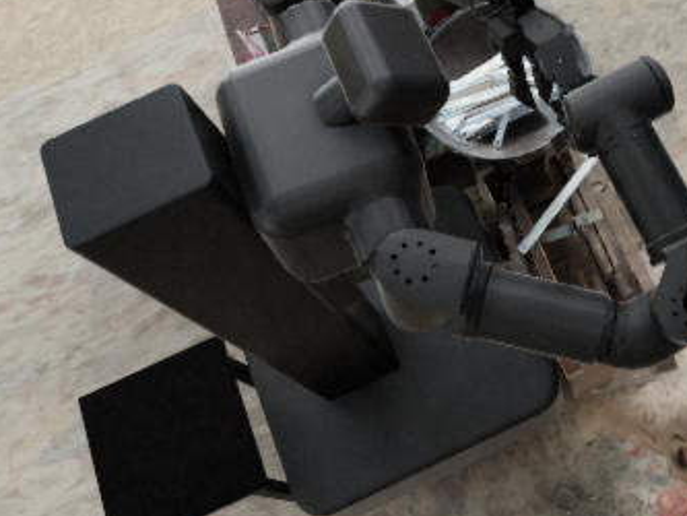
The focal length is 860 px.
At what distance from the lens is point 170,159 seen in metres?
0.98

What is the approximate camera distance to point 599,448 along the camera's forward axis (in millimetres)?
2027

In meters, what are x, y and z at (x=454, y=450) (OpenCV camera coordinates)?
(0.236, 0.400, 1.805)

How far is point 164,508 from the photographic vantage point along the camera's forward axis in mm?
1808

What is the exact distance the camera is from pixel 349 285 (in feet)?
4.30

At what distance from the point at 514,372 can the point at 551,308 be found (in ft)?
2.98

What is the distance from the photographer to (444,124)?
5.307ft

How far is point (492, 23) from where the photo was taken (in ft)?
4.42

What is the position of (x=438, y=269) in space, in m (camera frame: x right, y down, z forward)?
(0.105, 0.012, 0.933)

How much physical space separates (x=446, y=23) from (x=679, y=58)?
99.5 cm

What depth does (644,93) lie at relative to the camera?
955mm

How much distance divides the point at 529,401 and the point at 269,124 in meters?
0.99

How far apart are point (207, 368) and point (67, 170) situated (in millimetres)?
924

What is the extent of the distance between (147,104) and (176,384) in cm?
98.1

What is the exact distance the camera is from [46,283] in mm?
2577

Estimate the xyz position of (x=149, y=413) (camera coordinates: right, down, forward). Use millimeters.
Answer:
(-395, 320, 1882)

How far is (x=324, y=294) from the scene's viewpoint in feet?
4.27
